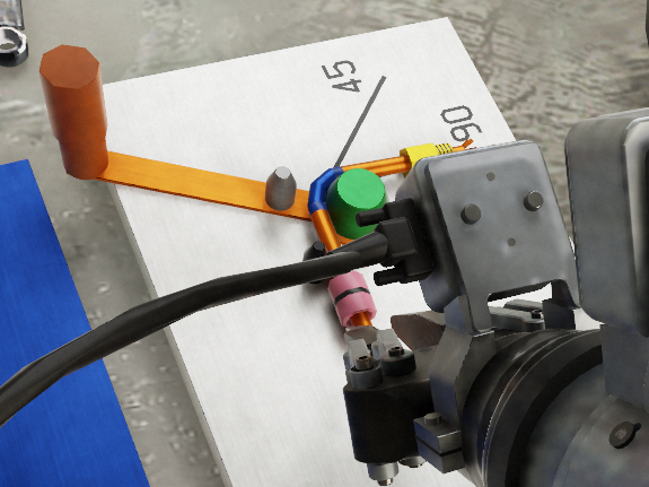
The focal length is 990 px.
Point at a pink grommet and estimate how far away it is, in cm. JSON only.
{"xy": [353, 285], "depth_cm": 43.9}
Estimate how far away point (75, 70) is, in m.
0.398
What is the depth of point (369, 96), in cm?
50.6
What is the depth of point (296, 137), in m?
0.486
